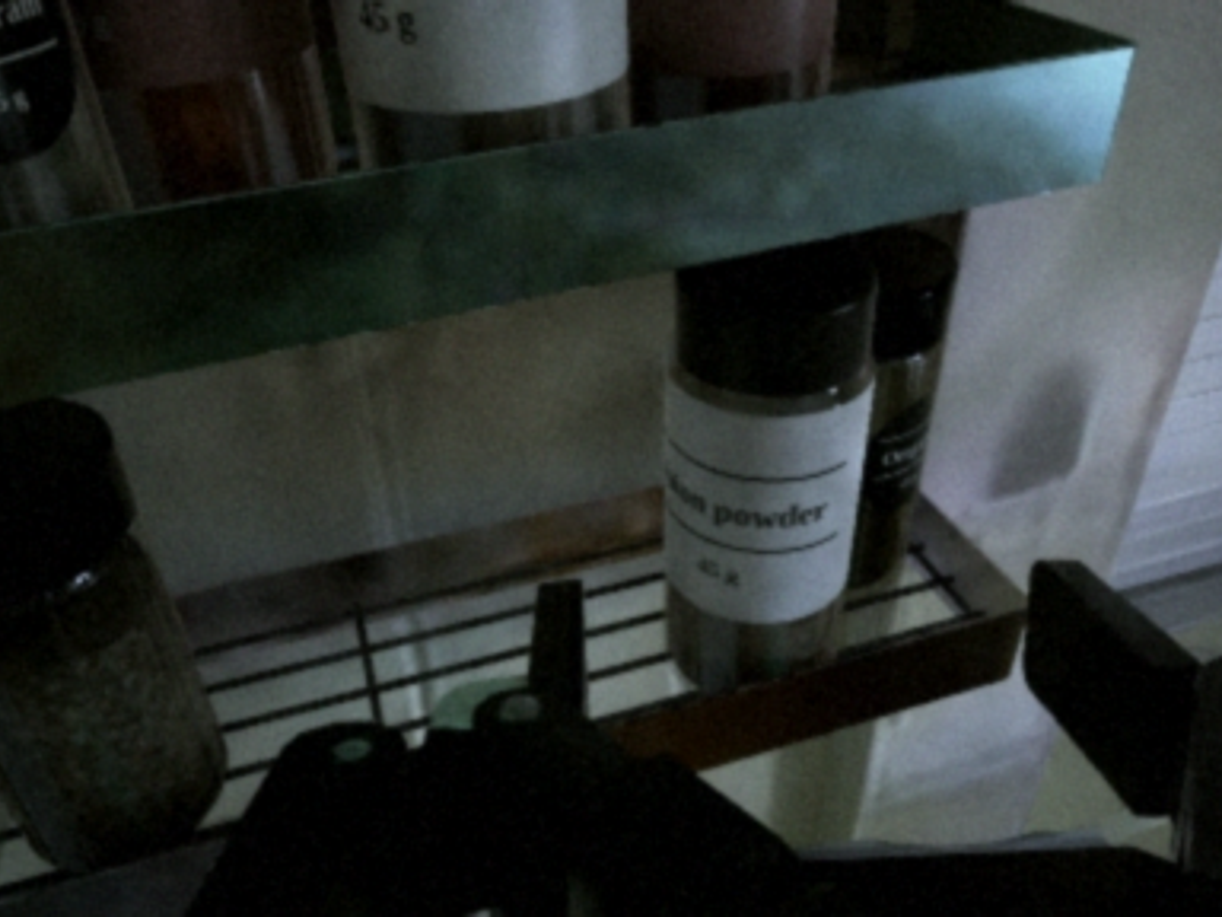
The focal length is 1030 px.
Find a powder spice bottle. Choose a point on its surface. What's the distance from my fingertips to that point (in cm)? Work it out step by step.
Where the fingertips would meet: pixel (796, 610), depth ≈ 17.2 cm
Powder spice bottle: pixel (736, 593), depth ≈ 22.3 cm
Ahead = object depth − fingertip depth = 22.3 − 17.2 = 5.1 cm
Right of the fingertips ≈ -0.3 cm
Down from the fingertips ≈ 0.4 cm
Distance = √(ahead² + right² + down²) = √(5.1² + (-0.3)² + 0.4²) = 5.1 cm
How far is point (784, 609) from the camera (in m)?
0.224
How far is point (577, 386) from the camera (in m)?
0.271
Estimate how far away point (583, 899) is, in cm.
9.9
